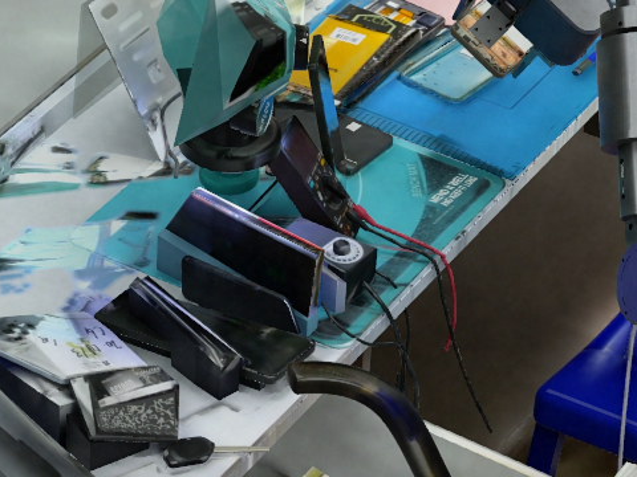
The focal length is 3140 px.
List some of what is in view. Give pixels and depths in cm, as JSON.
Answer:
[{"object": "speckled container", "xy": [154, 392], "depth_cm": 277.0}, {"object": "black phone", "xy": [327, 123], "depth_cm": 297.9}, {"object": "teal microscope", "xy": [223, 68], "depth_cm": 270.7}, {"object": "black bubble pouch", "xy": [388, 54], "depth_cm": 323.0}]

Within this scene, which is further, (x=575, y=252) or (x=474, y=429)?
(x=575, y=252)

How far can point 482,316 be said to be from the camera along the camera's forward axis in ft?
13.49

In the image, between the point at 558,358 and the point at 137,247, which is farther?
the point at 558,358

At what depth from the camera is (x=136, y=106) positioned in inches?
121.33

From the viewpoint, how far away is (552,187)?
14.296 ft

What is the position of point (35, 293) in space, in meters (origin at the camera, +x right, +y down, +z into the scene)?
(-0.264, 0.051, 2.920)

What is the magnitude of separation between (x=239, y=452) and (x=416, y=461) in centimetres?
19.2

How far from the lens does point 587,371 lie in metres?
3.29

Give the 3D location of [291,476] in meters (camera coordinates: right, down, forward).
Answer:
(-0.027, 0.232, 3.065)

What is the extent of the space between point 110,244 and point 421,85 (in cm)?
41.7

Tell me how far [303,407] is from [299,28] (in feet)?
1.20

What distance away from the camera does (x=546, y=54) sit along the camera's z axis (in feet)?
9.71

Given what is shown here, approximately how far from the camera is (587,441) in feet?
10.71

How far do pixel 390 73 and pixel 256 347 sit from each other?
501 millimetres

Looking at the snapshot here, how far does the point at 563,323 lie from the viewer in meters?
4.11

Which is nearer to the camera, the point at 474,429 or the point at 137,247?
the point at 137,247

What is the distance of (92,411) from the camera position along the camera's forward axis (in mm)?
2711
